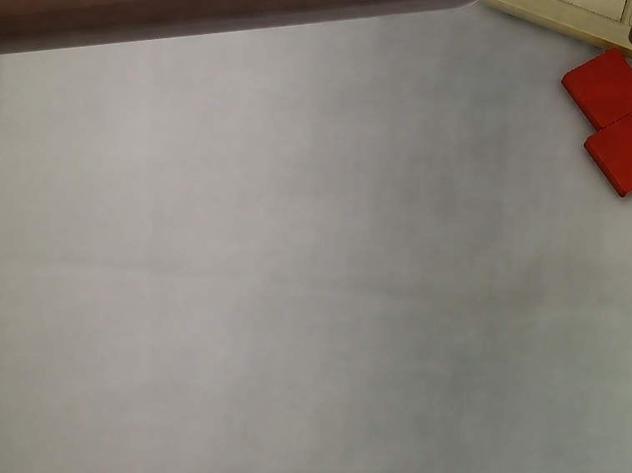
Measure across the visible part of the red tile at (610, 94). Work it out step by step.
Physical size ≈ 2.5 cm
Opposite edges: (587, 62), (625, 115)
Apparent size = sqrt((625 - 587)^2 + (115 - 62)^2) = 65 px
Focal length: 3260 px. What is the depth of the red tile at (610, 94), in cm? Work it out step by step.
Distance from the camera = focal length * physical size / apparent size = 3260 * 2.5 / 65 = 125.4 cm
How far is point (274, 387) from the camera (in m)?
1.128
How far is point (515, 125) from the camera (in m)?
1.197
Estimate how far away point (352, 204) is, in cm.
116.7
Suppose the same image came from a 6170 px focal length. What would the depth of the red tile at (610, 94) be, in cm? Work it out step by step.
Distance from the camera = focal length * physical size / apparent size = 6170 * 2.5 / 65 = 237.3 cm
